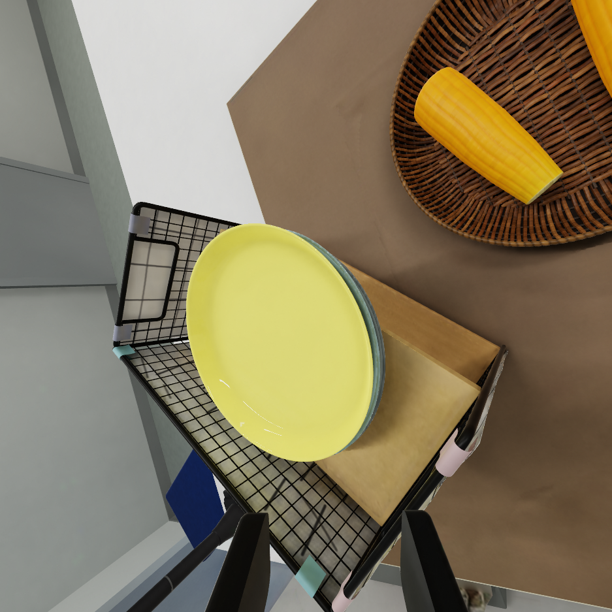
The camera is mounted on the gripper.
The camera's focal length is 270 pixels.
Measured in the wrist cam image, the yellow plate at (249, 306)'s vertical distance from the end effector's aim line is 4 centimetres up.
To face pixel (513, 269) head-on, the hand should translate 19 centimetres to the right and 7 centimetres up.
Relative to the jaws, the side-to-side position of the yellow plate at (249, 306) is 7 centimetres to the left.
As shown by the wrist cam, the gripper reaches pixel (498, 258) in aim by moving up.
To bring the tool in line with pixel (498, 258), nudge it right.
The gap between the jaw tips and pixel (501, 437) is about 32 centimetres.
